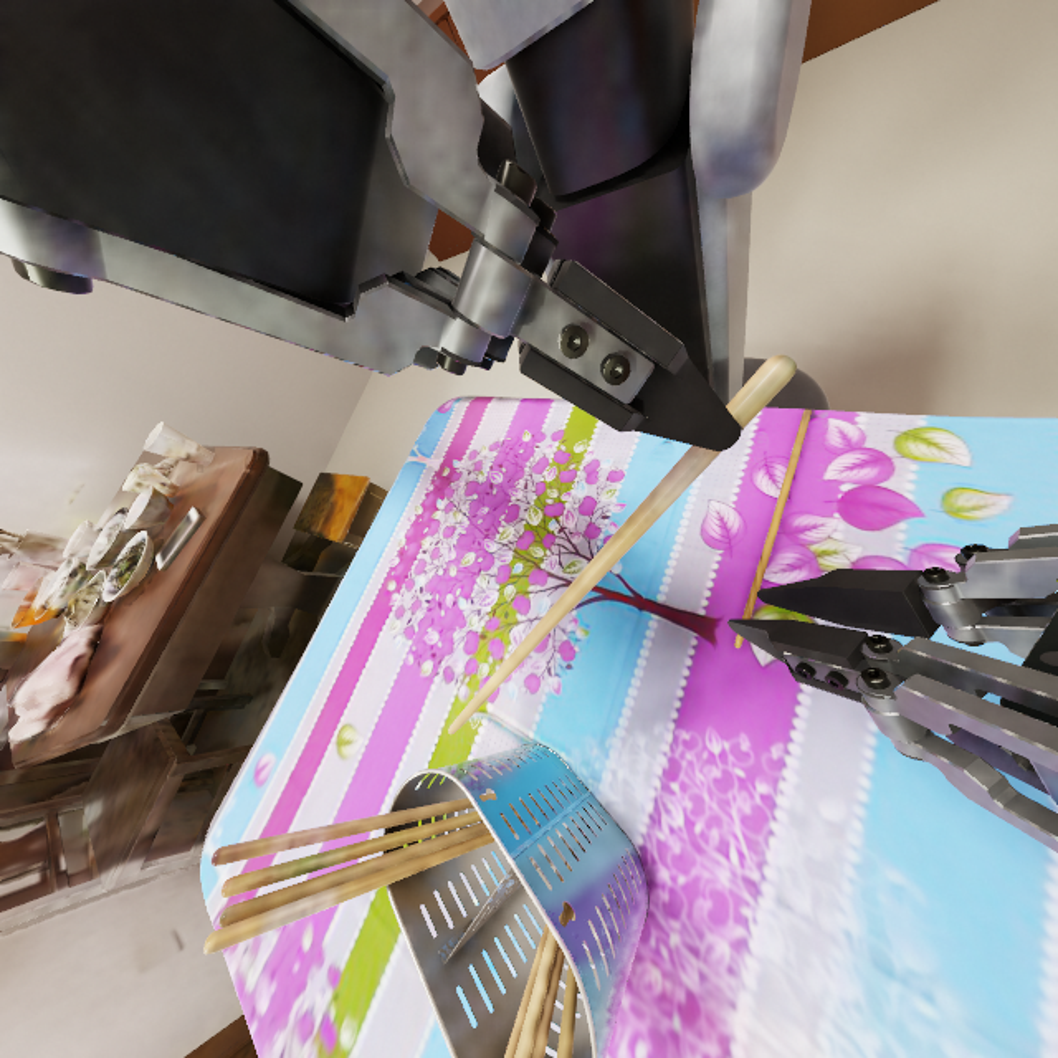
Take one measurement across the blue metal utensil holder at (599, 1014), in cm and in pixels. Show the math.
Physical size ≈ 17.3 cm
Edges: (390, 900), (649, 900)
Apparent size = 649 - 390 = 259 px
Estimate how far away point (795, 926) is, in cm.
21.4
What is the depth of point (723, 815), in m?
0.248
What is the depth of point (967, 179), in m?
1.000
